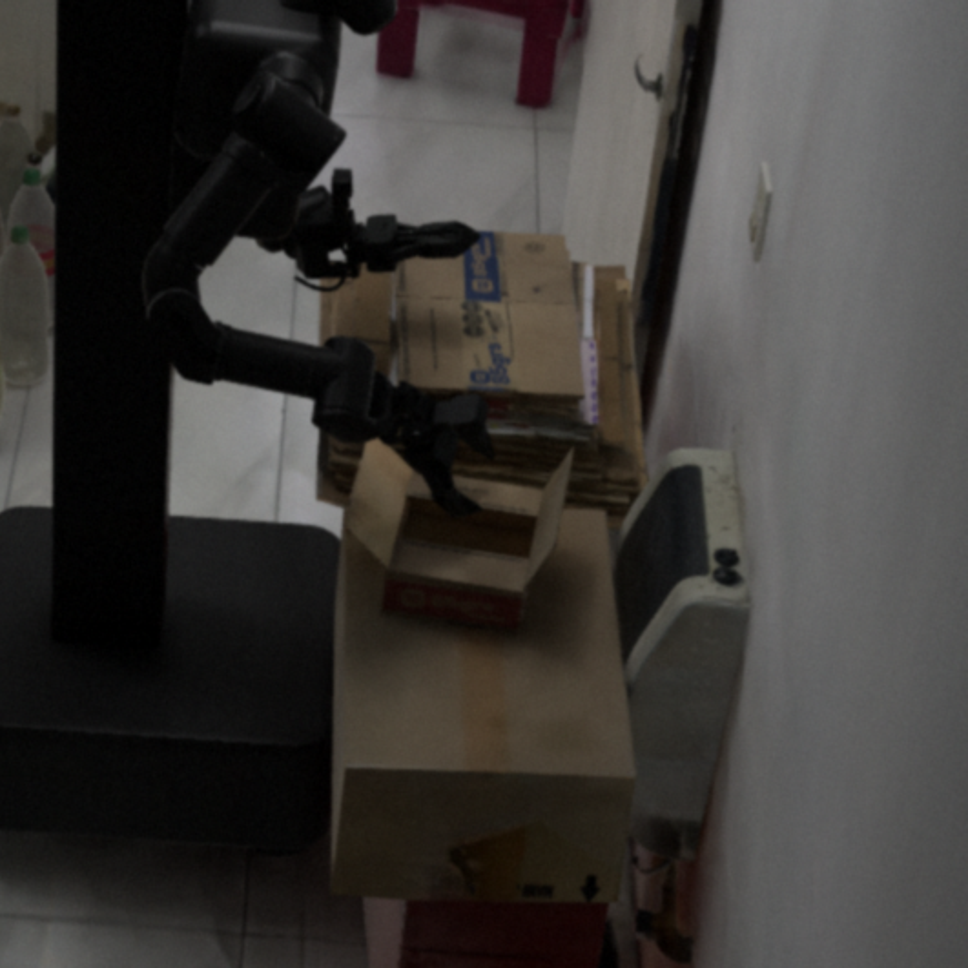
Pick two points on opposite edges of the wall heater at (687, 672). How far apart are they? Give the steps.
Real span ≈ 56.8 cm
Endpoints: (673, 452), (698, 838)
Span in the image = √((698 − 673)² + (838 − 452)²) = 387 px
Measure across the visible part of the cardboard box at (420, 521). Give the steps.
Real span ≈ 30.6 cm
Endpoints: (346, 510), (557, 543)
Span in the image = √((557 − 346)² + (543 − 510)²) = 214 px
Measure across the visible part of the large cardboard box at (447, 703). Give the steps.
Real span ≈ 41.3 cm
Endpoints: (333, 702), (628, 706)
Span in the image = √((628 − 333)² + (706 − 702)²) = 295 px
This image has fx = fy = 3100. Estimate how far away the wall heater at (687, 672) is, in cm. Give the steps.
Depth = focal length × real span ÷ span in the image = 3100 × 56.8 ÷ 387 = 455.0 cm
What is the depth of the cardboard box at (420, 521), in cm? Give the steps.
Depth = focal length × real span ÷ span in the image = 3100 × 30.6 ÷ 214 = 443.3 cm
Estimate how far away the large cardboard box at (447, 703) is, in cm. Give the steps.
Depth = focal length × real span ÷ span in the image = 3100 × 41.3 ÷ 295 = 434.0 cm
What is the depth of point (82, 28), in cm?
434.4
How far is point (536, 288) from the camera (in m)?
4.875
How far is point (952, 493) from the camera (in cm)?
303.3
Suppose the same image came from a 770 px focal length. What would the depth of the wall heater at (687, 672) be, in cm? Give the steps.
Depth = focal length × real span ÷ span in the image = 770 × 56.8 ÷ 387 = 113.0 cm
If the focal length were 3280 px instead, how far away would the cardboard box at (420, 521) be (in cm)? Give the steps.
Depth = focal length × real span ÷ span in the image = 3280 × 30.6 ÷ 214 = 469.0 cm
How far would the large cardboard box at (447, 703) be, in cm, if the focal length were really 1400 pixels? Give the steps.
Depth = focal length × real span ÷ span in the image = 1400 × 41.3 ÷ 295 = 196.0 cm
